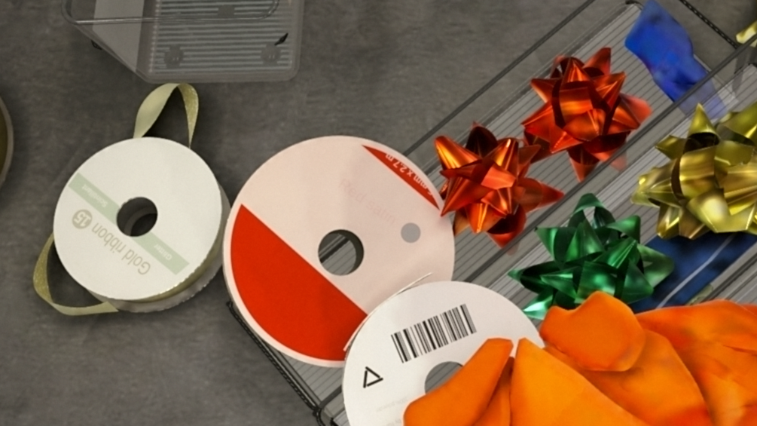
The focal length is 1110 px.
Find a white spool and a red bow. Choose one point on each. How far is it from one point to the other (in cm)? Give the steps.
White spool: at (127, 187), depth ≈ 53.3 cm
Red bow: at (476, 172), depth ≈ 50.0 cm
Difference in the image plane ≈ 16.7 cm
Depth difference = 53.3 - 50.0 = 3.3 cm
Total distance = sqrt(difference in the image plane^2 + depth difference^2) = sqrt(16.7^2 + 3.3^2) = 17.0 cm
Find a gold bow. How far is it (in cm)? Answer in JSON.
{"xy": [725, 181], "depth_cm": 43.7}
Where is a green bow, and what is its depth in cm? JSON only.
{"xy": [554, 282], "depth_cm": 45.1}
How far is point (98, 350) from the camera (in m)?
0.534
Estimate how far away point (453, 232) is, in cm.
49.1
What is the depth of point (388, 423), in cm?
42.8
